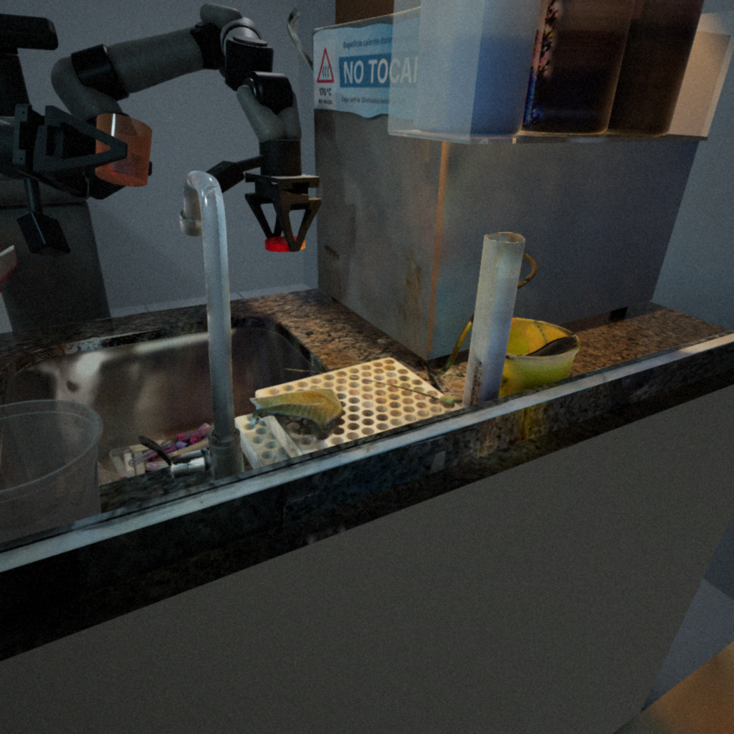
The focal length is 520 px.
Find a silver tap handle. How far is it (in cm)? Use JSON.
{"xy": [195, 465], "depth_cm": 45.4}
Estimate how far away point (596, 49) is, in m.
0.392
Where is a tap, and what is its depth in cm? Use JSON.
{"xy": [208, 194], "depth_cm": 38.6}
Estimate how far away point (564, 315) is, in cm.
83.4
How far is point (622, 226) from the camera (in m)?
0.814
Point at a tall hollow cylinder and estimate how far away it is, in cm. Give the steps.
Location: (501, 279)
Edge pixels: (473, 318), (511, 323)
Span in the image = √((511 − 473)² + (323 − 318)²) = 38 px
Physical span ≈ 3.7 cm
Distance from the camera = focal length × physical span ÷ span in the image = 520 × 3.7 ÷ 38 = 50.6 cm
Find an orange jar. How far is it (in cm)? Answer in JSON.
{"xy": [137, 170], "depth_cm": 54.5}
